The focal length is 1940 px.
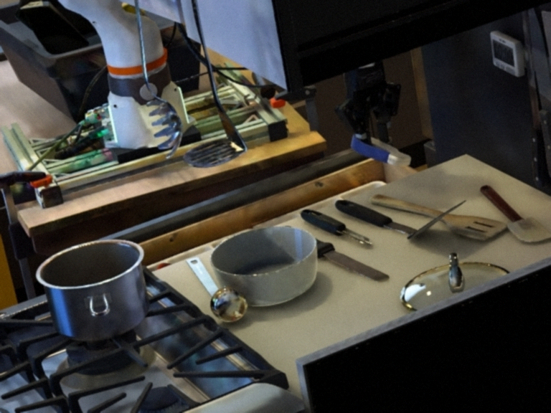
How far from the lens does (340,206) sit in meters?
3.38

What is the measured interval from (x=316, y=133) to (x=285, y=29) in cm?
127.3

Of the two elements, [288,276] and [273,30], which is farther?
[288,276]

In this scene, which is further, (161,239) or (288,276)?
(161,239)

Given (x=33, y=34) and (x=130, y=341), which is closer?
(x=130, y=341)

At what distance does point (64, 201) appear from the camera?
369.0 cm

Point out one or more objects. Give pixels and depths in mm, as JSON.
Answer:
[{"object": "stove", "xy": [29, 315], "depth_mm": 3158}, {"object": "wooden slotted turner", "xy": [476, 224], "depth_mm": 3244}, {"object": "steel saucepan", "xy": [92, 289], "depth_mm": 2964}, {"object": "grey bowl", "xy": [292, 260], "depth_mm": 3232}, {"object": "black handled peeler", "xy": [318, 216], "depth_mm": 3346}, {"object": "brown handled spatula", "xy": [519, 228], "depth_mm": 3205}]

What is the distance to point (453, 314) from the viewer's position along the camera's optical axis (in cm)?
280.0

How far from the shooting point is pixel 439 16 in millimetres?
2635

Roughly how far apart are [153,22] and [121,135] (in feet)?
0.74

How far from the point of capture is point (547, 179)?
3.30 meters

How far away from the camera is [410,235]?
3.23 meters

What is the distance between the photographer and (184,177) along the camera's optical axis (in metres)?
3.71

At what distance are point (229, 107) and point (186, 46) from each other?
0.488 ft

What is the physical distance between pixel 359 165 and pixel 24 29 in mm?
839

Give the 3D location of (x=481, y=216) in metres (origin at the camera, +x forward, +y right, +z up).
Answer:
(3.290, 0.349, -0.018)

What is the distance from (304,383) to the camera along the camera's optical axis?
2727 millimetres

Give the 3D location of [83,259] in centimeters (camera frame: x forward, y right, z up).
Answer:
(311.0, -30.8, -8.6)
